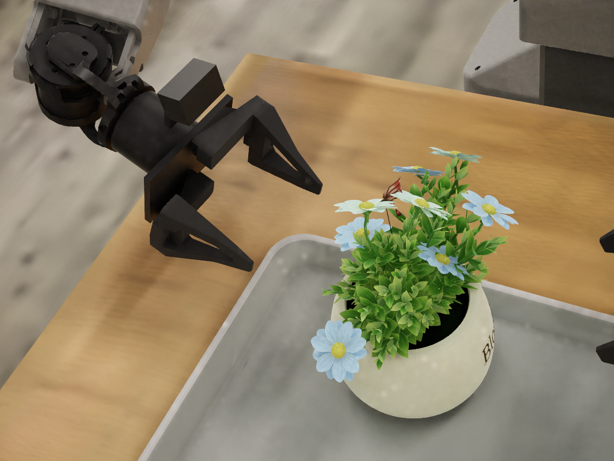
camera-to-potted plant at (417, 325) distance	63.6 centimeters
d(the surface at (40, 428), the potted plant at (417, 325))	32.8 centimeters
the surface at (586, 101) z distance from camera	129.0 centimeters
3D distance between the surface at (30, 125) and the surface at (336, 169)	150.0 centimeters
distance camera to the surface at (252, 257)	86.0 centimeters
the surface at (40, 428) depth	77.8 centimeters
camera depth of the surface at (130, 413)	77.4 centimeters
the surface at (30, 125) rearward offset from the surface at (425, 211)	162.2 centimeters
